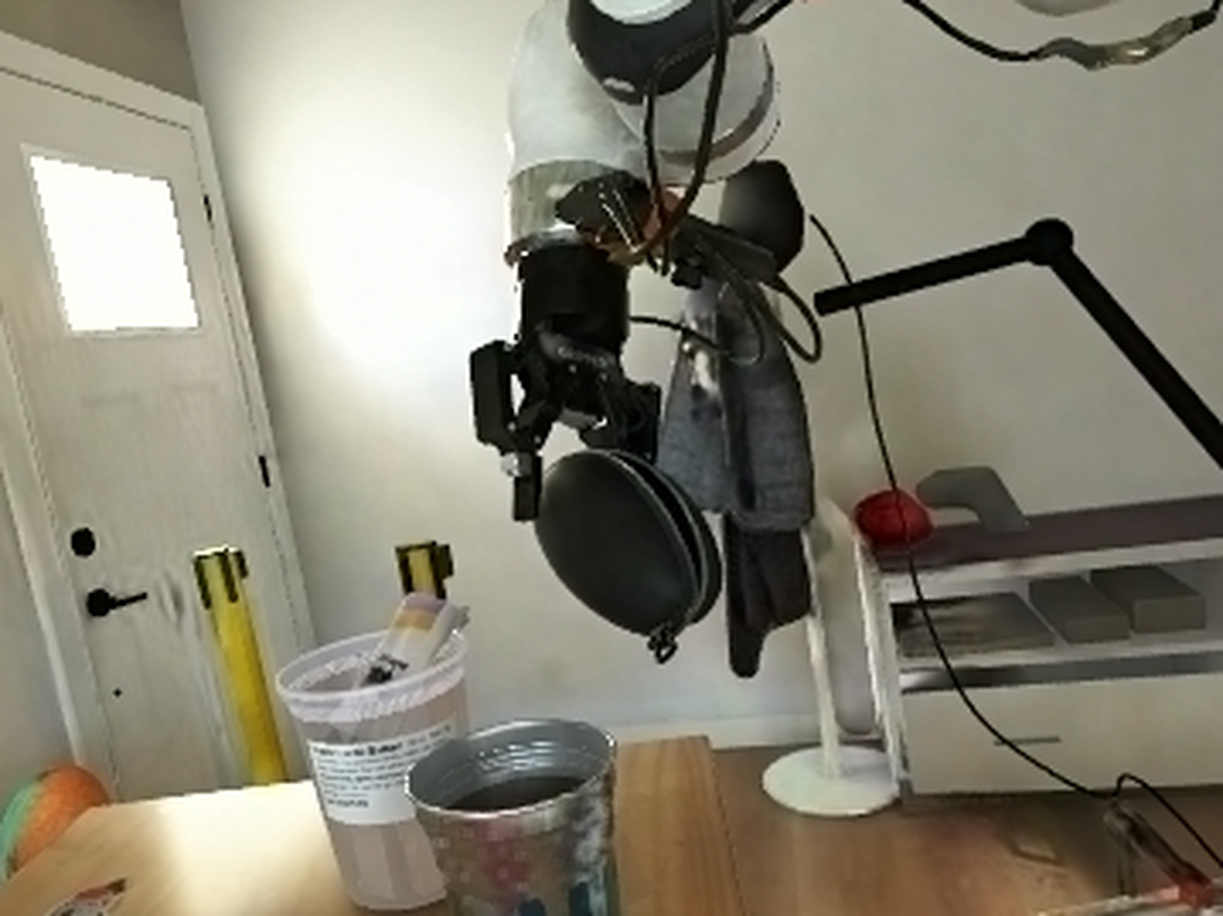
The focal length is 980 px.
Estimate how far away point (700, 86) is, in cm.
55.0
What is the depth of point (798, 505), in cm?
228.5
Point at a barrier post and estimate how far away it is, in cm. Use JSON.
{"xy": [240, 645], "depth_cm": 182.9}
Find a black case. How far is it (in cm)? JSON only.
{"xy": [597, 549], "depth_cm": 51.8}
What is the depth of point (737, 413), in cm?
228.3
